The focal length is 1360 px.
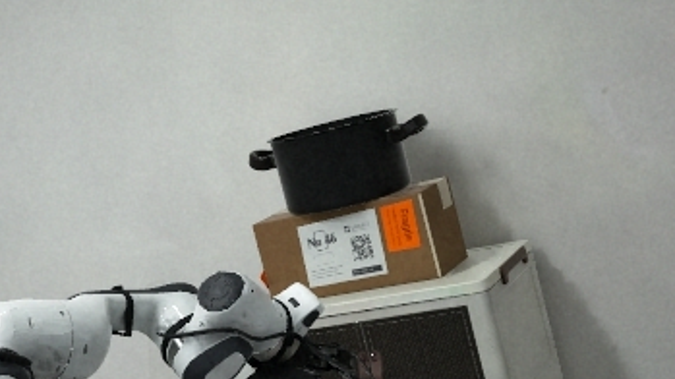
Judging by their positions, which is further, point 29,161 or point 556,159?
point 29,161

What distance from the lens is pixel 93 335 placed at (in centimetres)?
180.2

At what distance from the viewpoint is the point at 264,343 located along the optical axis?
1996mm

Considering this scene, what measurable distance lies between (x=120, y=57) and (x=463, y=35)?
0.769m

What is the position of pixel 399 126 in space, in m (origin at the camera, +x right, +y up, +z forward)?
(0.107, 0.108, 2.342)

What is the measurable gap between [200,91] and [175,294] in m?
0.830

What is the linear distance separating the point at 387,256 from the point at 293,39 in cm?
53.0

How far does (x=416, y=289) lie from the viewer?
2.276m

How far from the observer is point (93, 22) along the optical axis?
2.849 metres

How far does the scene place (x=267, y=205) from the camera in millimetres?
2748

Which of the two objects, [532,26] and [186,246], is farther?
[186,246]

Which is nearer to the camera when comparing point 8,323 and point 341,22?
point 8,323

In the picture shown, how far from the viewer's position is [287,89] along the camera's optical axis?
2673mm

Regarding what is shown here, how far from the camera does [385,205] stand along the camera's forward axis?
2.336 meters

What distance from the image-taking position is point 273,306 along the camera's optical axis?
1986 millimetres

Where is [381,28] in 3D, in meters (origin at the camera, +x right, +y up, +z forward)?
(0.084, 0.304, 2.554)

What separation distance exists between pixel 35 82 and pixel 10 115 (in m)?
0.109
